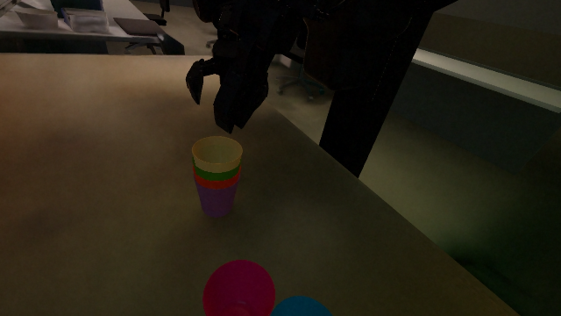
- the spot at pixel 365,100 observed depth: 0.761 m.
- estimated depth of the cream cup at 214,156: 0.426 m.
- distance camera to the spot at pixel 381,58: 0.687 m.
- which farther the purple cup at 220,206 or the spot at pixel 305,3: The purple cup at 220,206.
- the orange-red cup at 228,182 distance from lens: 0.382 m.
- the spot at pixel 151,32 depth (from camera): 1.389 m.
- viewer distance to the spot at pixel 389,27: 0.586 m.
- camera depth of the spot at pixel 347,38: 0.584 m.
